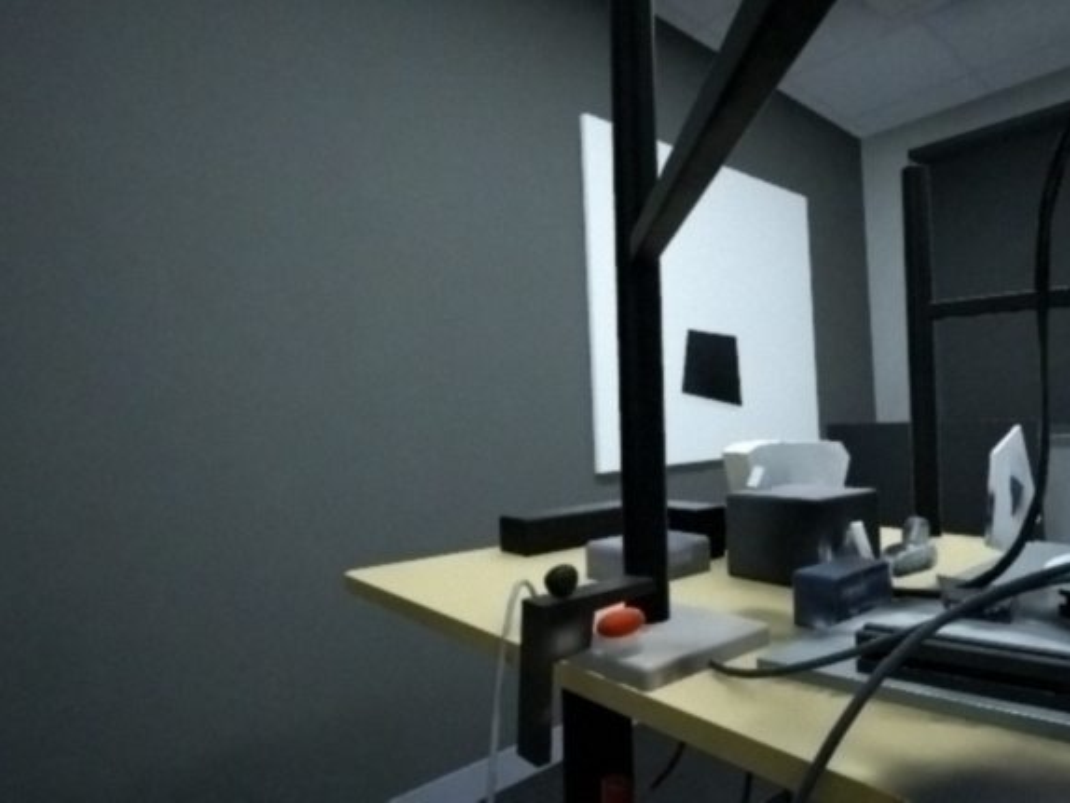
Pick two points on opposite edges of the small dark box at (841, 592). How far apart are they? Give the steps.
Physical span ≈ 4.9 cm
Edge pixels: (833, 561), (849, 618)
Span in the image = √((849 - 833)² + (618 - 561)²) = 59 px
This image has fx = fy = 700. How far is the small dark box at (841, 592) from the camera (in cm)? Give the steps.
Depth = focal length · physical span / span in the image = 700 · 4.9 / 59 = 58.1 cm
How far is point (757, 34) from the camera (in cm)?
22.0
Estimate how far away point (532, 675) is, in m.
0.440
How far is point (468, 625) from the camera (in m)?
0.574
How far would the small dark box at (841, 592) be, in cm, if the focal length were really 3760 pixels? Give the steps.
Depth = focal length · physical span / span in the image = 3760 · 4.9 / 59 = 312.3 cm
